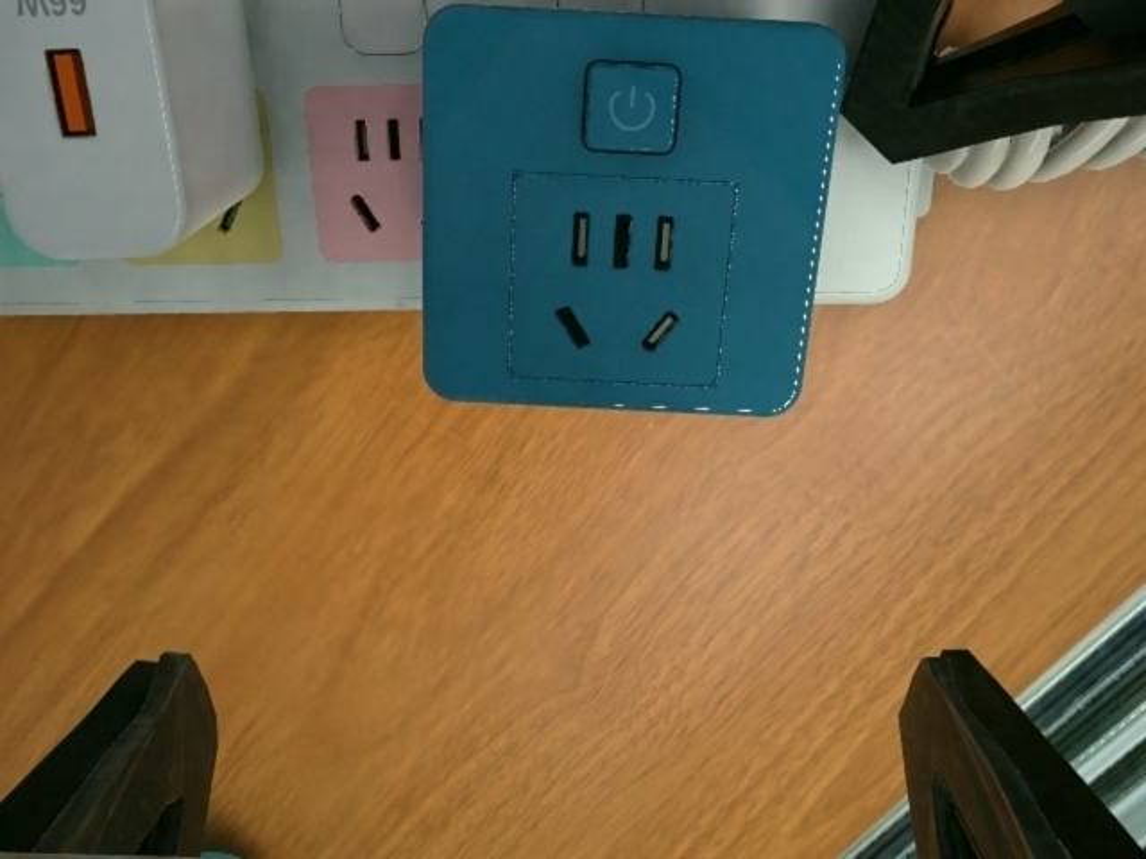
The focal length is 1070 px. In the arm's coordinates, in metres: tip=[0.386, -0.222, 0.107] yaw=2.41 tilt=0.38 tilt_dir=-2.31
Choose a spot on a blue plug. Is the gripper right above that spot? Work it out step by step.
Blue plug: at (602, 153)
Where the gripper would land: (562, 332)
Offset right in the image ≈ 0.006 m
Offset up in the image ≈ 0.053 m
Image right, in the arm's axes = (cos(yaw), sin(yaw)) = (cos(2.41), sin(2.41)) = (-0.744, 0.668)
Image up, in the arm's axes = (-sin(yaw), cos(yaw)) = (-0.668, -0.744)
Move = offset right × image right + offset up × image up = 0.006 × (-0.744, 0.668) + 0.053 × (-0.668, -0.744) = (-0.040, -0.035) m
New position = tip + move = (0.386, -0.222) + (-0.040, -0.035) = (0.346, -0.257) m
Length of the move = √((-0.040)² + (-0.035)²) = 0.053 m
Lined up (within 0.02 m)? 0.053 ≥ 0.02, so no
